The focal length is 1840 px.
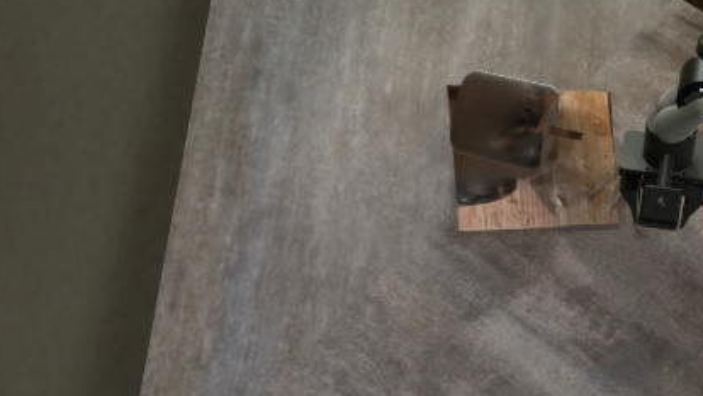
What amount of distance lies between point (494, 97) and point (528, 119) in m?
0.048

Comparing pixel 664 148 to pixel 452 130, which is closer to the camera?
pixel 664 148

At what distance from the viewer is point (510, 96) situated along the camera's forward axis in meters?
2.107

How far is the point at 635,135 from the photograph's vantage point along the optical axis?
204.7cm

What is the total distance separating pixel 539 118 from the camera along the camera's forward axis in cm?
209.3

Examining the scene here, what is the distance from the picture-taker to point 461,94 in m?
2.119

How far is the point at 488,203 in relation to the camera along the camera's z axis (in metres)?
2.154

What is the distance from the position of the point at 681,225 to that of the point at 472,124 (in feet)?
0.862

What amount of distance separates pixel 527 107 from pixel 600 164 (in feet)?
0.434

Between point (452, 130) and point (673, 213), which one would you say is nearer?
point (673, 213)

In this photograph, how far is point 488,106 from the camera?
6.912 feet

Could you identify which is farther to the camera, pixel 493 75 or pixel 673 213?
pixel 493 75

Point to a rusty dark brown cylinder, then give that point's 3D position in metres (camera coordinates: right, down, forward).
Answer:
(520, 136), at (0.193, -0.070, 2.099)

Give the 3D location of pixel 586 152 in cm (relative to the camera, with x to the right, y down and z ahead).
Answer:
(27.9, -5.4, 217.9)

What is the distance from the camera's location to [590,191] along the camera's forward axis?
2.151 meters

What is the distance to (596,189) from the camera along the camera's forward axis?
2.151 meters

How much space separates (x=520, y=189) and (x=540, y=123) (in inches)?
4.00

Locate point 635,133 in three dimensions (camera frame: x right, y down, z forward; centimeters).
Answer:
(31.7, -7.2, 204.9)
